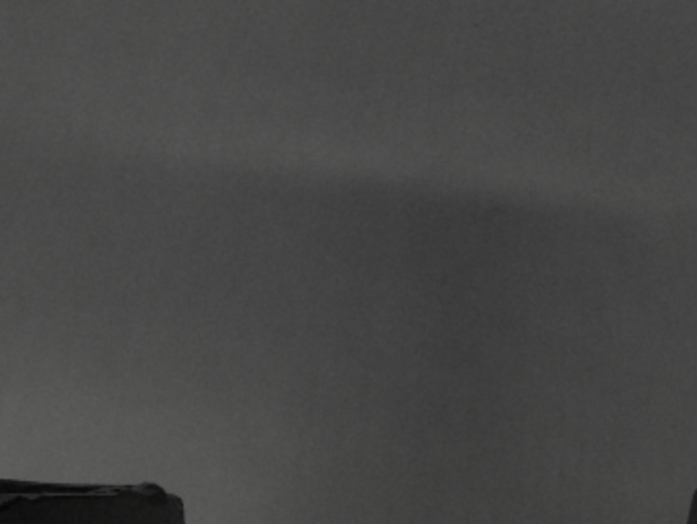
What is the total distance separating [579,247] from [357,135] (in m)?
0.051

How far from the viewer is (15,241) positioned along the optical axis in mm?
204

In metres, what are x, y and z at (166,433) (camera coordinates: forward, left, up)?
(0.192, 0.030, -0.029)

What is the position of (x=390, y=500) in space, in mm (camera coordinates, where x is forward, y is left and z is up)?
(192, -7, -41)

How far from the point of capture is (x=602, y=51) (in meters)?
0.249

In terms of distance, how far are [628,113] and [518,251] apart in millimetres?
47

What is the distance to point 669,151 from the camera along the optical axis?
23.8cm

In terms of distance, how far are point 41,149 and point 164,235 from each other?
29 mm

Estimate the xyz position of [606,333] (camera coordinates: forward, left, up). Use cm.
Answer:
(21.5, -5.0, -1.4)

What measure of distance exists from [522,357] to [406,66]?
70 millimetres

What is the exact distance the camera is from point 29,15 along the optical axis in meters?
0.228

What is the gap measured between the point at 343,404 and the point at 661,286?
0.232 feet

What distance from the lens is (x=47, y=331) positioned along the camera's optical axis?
197mm

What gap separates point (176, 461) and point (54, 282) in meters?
0.039

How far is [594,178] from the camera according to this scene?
23.2 centimetres

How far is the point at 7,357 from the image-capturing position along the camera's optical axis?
0.637 ft

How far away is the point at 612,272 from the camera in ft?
0.726

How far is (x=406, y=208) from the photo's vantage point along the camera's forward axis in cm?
22.1
